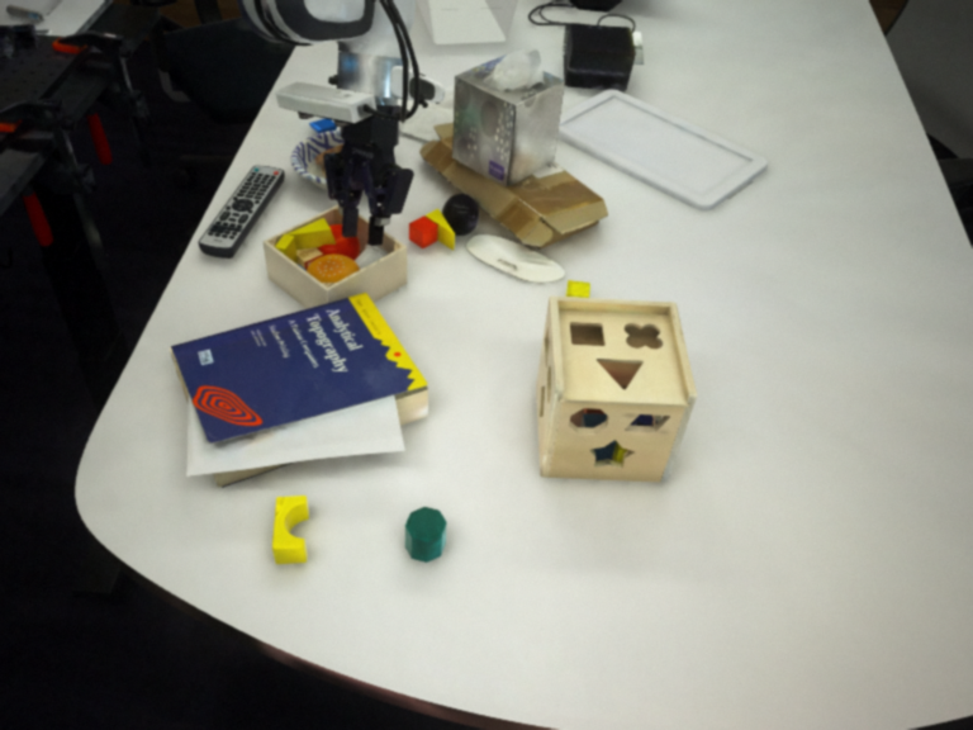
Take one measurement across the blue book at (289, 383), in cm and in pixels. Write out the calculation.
Actual size ≈ 23.8 cm
Endpoints: (195, 410), (406, 352)
Size in the image = √((406 - 195)² + (410 - 352)²) = 219 px
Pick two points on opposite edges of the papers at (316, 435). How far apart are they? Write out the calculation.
Actual size ≈ 21.8 cm
Endpoints: (187, 435), (402, 435)
Size in the image = 402 - 187 = 215 px
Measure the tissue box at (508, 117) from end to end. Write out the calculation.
Actual size ≈ 17.7 cm
Endpoints: (506, 186), (510, 54)
Size in the image = √((510 - 506)² + (186 - 54)²) = 132 px
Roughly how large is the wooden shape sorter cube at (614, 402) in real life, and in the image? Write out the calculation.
Actual size ≈ 19.6 cm
Endpoints: (611, 480), (620, 299)
Size in the image = √((620 - 611)² + (480 - 299)²) = 181 px
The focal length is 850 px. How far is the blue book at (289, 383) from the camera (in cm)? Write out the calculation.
Depth = focal length · actual size / size in the image = 850 · 23.8 / 219 = 92.4 cm
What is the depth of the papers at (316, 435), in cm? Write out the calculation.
Depth = focal length · actual size / size in the image = 850 · 21.8 / 215 = 86.2 cm
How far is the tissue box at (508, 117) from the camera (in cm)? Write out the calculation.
Depth = focal length · actual size / size in the image = 850 · 17.7 / 132 = 114.0 cm
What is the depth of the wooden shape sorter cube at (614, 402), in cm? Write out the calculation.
Depth = focal length · actual size / size in the image = 850 · 19.6 / 181 = 92.0 cm
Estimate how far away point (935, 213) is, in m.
1.331
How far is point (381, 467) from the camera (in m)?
0.915
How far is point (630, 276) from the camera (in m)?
1.173
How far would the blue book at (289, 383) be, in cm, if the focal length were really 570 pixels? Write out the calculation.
Depth = focal length · actual size / size in the image = 570 · 23.8 / 219 = 61.9 cm
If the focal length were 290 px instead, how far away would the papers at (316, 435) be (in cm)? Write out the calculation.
Depth = focal length · actual size / size in the image = 290 · 21.8 / 215 = 29.4 cm
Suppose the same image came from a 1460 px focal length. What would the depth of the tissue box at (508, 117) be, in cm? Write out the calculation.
Depth = focal length · actual size / size in the image = 1460 · 17.7 / 132 = 195.8 cm
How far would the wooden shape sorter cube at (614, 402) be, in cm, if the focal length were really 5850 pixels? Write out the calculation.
Depth = focal length · actual size / size in the image = 5850 · 19.6 / 181 = 633.5 cm
